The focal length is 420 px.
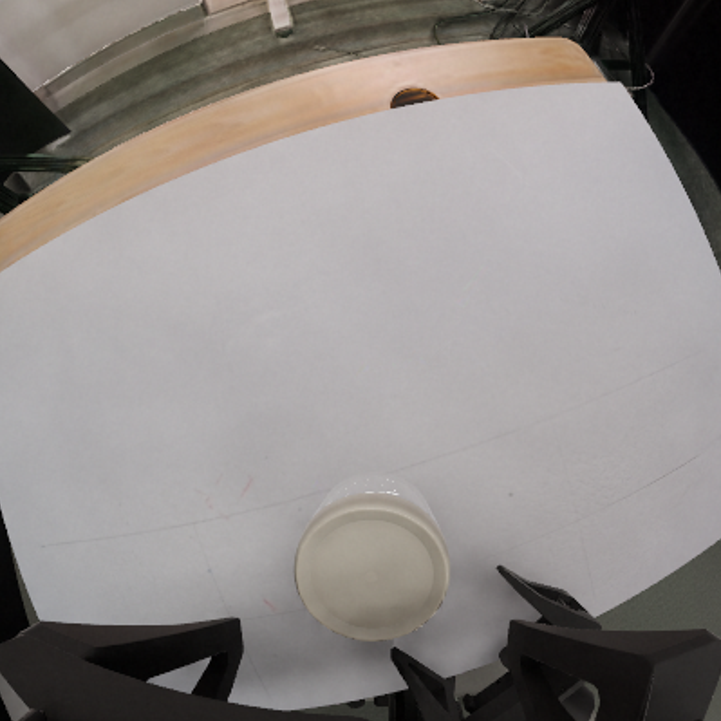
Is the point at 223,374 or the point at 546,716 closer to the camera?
the point at 546,716

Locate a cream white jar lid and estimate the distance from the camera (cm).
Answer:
(387, 559), 19.3 cm

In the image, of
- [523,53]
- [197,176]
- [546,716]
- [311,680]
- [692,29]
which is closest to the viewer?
[546,716]

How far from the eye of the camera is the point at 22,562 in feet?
1.01

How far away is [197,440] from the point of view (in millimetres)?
312

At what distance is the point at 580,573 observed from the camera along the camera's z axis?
28.3 centimetres

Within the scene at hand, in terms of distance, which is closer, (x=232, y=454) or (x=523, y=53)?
(x=232, y=454)

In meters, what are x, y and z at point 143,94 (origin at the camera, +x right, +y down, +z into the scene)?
(-0.782, -0.927, 1.127)

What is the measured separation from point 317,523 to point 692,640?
0.17 metres

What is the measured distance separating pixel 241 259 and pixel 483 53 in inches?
13.91

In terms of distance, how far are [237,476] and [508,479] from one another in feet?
0.69

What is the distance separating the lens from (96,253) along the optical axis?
33.8 cm

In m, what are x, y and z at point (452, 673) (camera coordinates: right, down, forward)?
(0.074, 0.266, 0.278)

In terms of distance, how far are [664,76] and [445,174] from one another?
141.8cm

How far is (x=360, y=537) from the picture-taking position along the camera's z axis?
0.20 meters

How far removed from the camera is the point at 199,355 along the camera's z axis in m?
0.32

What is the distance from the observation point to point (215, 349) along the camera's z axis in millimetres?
320

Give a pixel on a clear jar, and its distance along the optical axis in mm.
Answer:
[371,488], 224 mm

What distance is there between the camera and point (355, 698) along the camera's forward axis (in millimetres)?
279
